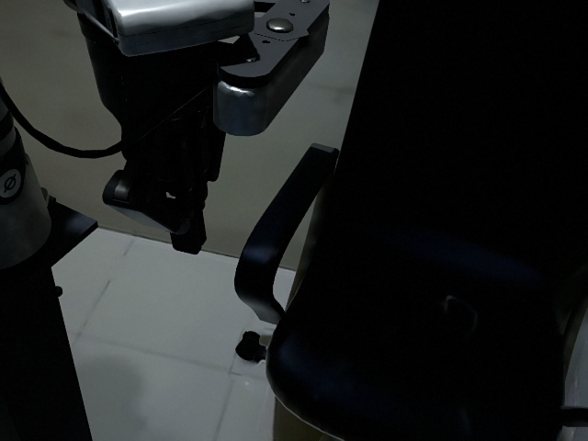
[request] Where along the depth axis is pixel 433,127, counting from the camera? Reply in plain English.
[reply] 1080 millimetres or so.
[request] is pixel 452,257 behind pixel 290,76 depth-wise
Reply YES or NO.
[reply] YES
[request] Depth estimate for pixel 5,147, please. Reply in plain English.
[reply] Looks like 643 millimetres.
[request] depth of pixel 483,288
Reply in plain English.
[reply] 1087 millimetres from the camera.
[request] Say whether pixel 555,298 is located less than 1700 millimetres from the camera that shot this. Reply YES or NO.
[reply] YES
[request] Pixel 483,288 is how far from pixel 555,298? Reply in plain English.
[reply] I'd say 123 millimetres.
